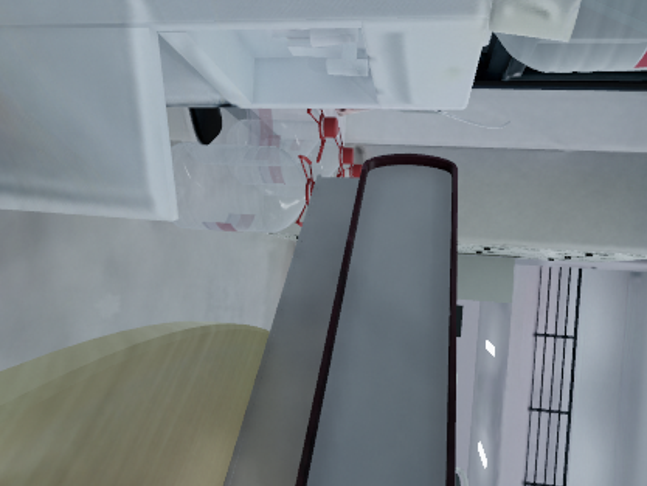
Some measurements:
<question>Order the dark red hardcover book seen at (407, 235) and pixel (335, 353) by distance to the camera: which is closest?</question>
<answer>That would be pixel (335, 353).</answer>
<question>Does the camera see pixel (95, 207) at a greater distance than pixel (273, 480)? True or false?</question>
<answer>True.</answer>
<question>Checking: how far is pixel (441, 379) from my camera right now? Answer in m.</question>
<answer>Close to 0.131 m.</answer>
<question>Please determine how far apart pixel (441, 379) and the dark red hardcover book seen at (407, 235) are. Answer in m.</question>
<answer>About 0.062 m, straight-line.</answer>
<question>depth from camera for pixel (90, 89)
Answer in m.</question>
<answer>Estimated at 0.714 m.</answer>
